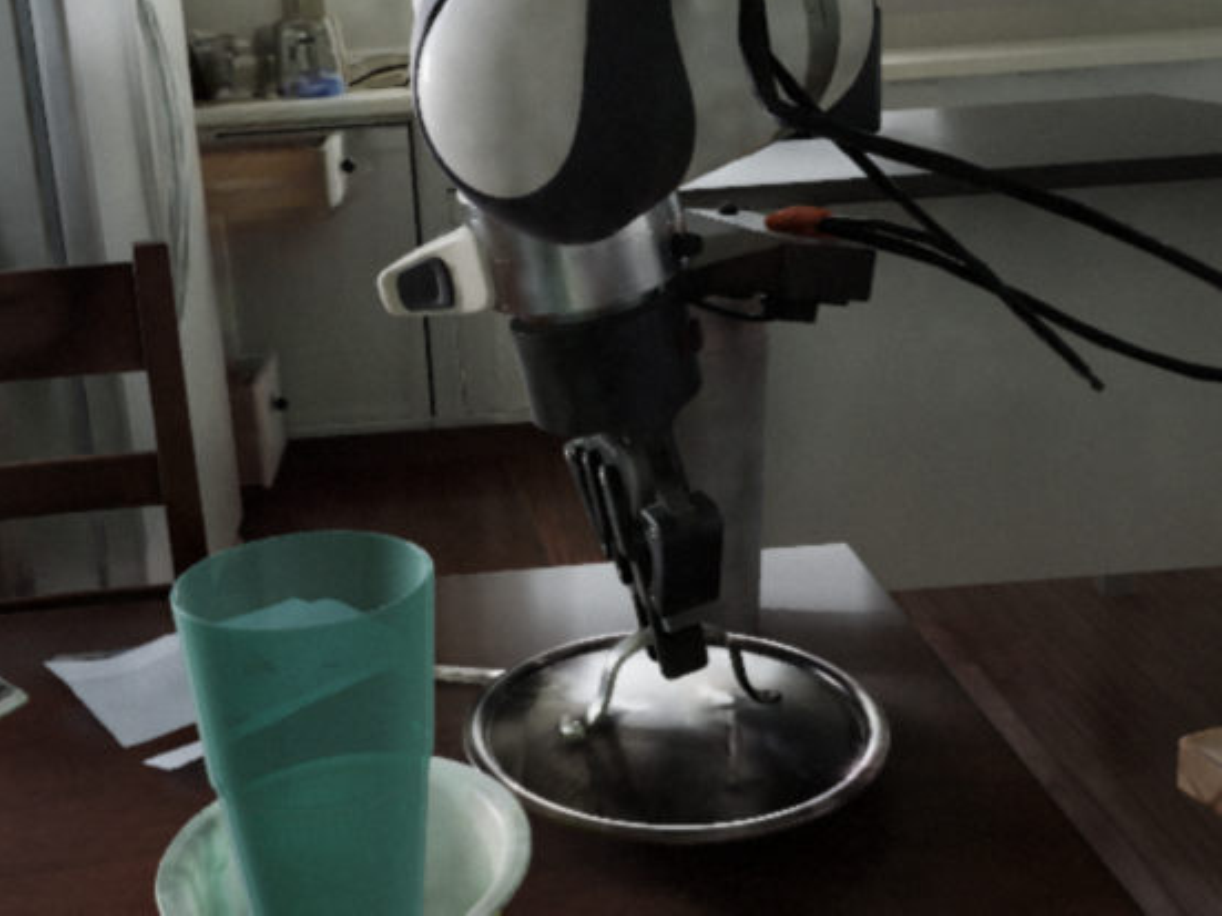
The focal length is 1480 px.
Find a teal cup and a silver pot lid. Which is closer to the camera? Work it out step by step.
Teal cup: at (331, 808), depth ≈ 47.9 cm
Silver pot lid: at (637, 759), depth ≈ 64.1 cm
Depths: 47.9 < 64.1
Answer: teal cup
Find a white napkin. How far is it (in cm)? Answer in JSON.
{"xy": [154, 693], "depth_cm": 78.7}
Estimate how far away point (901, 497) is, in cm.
185.3
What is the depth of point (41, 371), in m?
1.021
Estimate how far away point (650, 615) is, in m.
0.649
